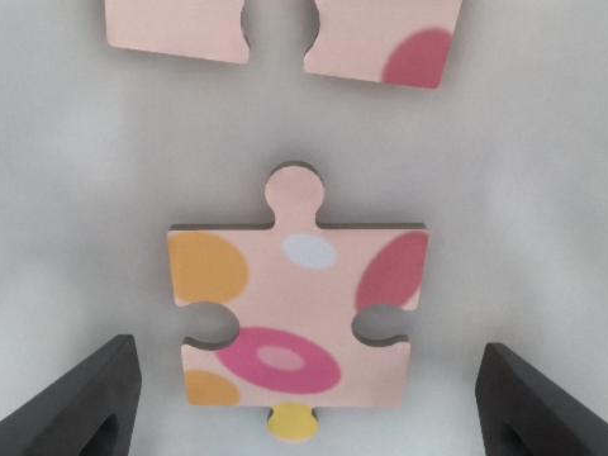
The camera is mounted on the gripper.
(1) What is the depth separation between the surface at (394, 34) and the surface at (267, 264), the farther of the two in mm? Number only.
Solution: 21
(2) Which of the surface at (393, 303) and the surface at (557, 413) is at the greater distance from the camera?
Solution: surface at (393, 303)
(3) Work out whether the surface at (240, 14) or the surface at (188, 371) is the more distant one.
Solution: surface at (188, 371)
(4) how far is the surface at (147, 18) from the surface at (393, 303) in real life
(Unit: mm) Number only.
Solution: 66
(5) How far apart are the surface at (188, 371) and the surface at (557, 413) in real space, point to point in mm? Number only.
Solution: 72
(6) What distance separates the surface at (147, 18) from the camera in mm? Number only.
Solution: 80
